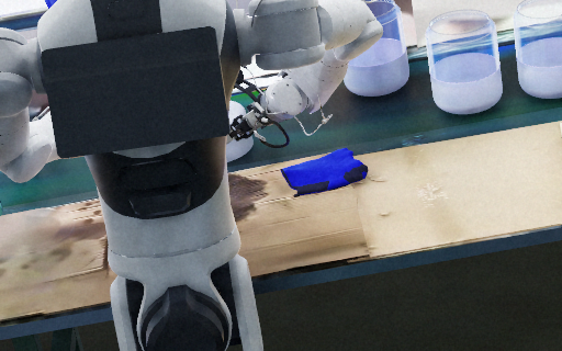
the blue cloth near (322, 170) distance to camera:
3.03 m
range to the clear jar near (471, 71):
3.14 m
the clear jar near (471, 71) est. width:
0.15 m
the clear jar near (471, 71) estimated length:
0.23 m
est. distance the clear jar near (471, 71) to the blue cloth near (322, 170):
0.39 m
